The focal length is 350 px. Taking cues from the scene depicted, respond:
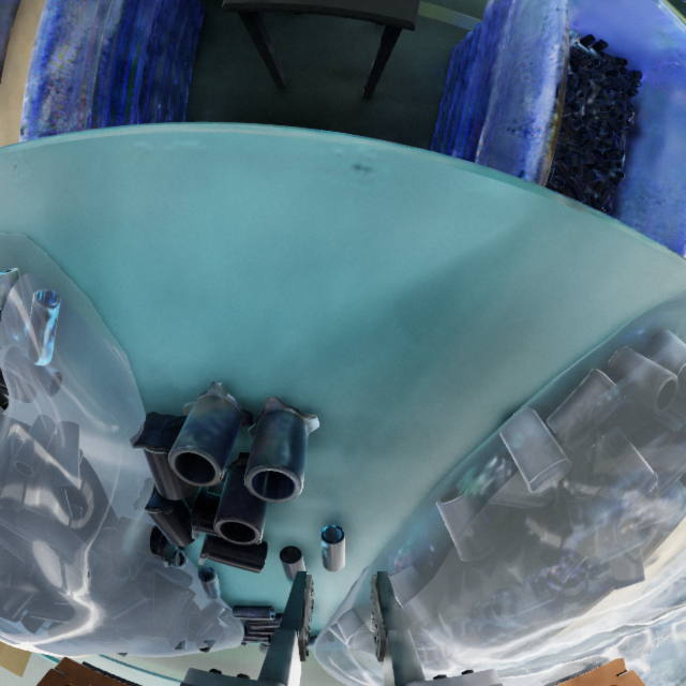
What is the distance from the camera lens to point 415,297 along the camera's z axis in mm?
115

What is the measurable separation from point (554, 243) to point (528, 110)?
0.343 m

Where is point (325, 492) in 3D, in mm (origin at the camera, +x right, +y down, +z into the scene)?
(-8, 70, 152)

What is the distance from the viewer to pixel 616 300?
0.118 m

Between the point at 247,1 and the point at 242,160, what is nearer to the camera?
the point at 242,160

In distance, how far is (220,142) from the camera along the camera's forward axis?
0.092 meters

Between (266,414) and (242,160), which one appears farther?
(266,414)

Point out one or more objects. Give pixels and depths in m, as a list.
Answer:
- hollow cylinder (221,428): 0.111 m
- tube (269,612): 0.199 m

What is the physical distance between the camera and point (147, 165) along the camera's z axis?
92 millimetres

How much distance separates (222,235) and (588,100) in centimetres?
73.4

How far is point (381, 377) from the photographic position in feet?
0.418

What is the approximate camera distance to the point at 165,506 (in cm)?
12.9

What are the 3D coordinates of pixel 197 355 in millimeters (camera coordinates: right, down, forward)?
(-54, 5, 121)

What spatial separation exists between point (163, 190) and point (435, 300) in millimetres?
100

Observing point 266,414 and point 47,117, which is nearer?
point 266,414

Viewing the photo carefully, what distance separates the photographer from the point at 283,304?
0.115m

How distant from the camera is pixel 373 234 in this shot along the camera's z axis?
0.348 ft

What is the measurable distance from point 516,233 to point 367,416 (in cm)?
8.9
